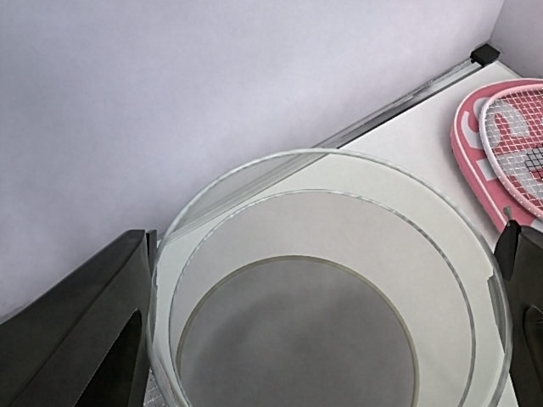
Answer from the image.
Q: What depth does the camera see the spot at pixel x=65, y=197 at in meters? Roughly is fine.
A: 0.51 m
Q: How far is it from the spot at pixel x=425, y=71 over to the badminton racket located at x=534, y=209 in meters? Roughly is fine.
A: 0.28 m
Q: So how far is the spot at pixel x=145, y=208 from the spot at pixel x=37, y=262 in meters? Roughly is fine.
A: 0.12 m
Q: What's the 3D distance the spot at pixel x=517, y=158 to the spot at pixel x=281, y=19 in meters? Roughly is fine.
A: 0.34 m
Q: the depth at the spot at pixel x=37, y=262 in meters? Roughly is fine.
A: 0.54 m
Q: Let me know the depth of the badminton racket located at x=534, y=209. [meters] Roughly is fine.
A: 0.59 m
